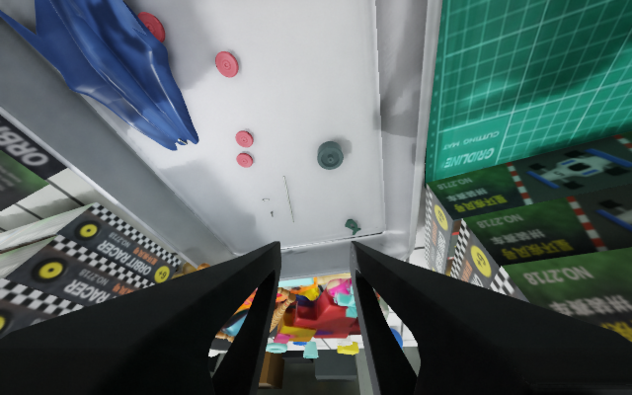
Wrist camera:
With pixel (260, 79) set to zero depth, pixel (375, 198) sits at 6.8 cm.
The blue body shell near (137, 89) lies at roughly 12.5 cm from the camera.
From the lens, pixel (539, 302) is about 9.4 cm away.
